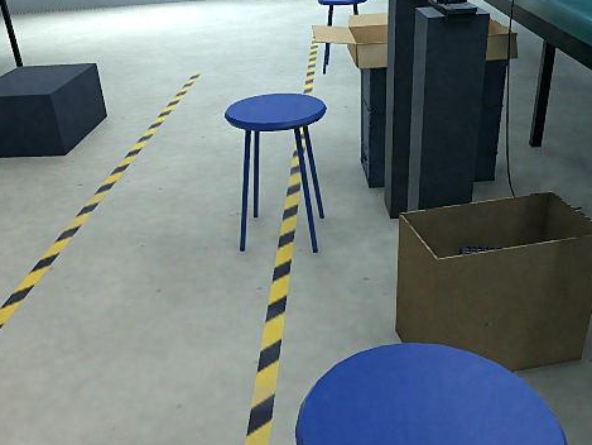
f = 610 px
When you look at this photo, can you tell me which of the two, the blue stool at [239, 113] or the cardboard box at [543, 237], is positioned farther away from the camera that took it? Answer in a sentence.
The blue stool is deeper.

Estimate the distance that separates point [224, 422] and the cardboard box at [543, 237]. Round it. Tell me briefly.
Approximately 0.9 metres.

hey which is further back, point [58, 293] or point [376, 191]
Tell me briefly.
Probably point [376, 191].

